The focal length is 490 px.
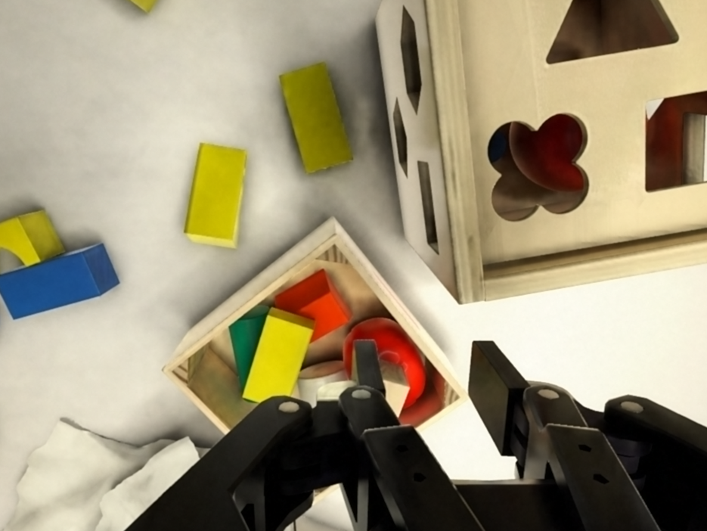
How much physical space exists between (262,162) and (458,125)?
16.9 cm

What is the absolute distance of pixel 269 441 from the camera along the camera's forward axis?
0.337 ft

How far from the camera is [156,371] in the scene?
34.8 cm

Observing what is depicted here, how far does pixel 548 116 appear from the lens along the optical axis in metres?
0.19

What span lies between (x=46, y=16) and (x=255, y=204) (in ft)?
0.54

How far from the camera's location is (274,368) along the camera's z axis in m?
0.30

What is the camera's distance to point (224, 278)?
0.33m

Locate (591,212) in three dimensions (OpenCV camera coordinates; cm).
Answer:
(9.6, -2.1, 20.2)

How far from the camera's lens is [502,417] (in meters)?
0.14

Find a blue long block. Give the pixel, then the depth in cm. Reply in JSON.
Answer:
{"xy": [76, 273], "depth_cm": 29.8}

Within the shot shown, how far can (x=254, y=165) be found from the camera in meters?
0.32

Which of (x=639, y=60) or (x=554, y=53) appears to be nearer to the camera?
(x=639, y=60)

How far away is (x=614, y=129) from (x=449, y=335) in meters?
0.19

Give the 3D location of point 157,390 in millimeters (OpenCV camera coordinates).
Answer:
(-145, 92, 352)

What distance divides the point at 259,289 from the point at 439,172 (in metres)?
0.14

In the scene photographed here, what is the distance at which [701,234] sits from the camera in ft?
0.66

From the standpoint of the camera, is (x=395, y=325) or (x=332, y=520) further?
(x=332, y=520)

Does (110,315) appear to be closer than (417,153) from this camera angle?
No
